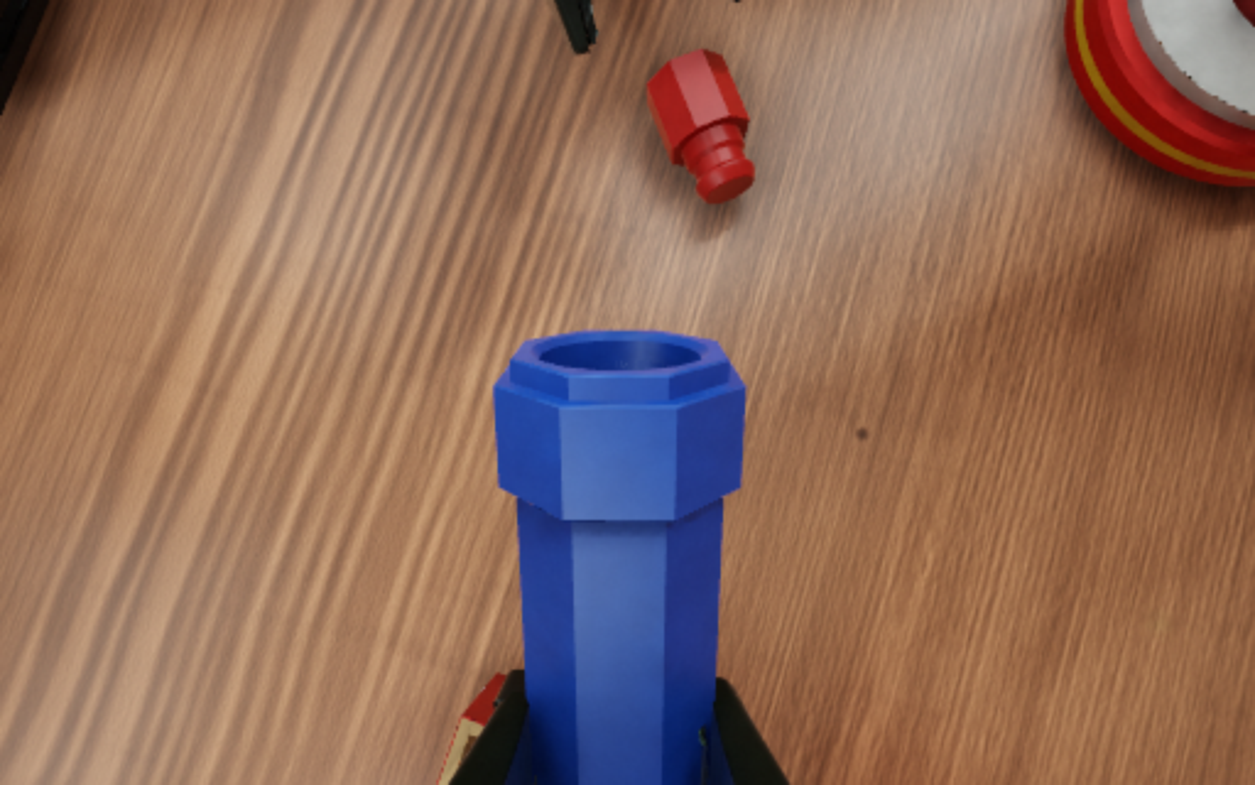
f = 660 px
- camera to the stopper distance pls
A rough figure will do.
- 21 centimeters
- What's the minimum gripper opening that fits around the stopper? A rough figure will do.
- 3 centimeters
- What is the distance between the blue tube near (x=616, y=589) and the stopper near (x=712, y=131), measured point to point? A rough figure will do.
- 17 centimeters
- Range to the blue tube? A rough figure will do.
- 8 centimeters
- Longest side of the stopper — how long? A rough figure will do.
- 5 centimeters
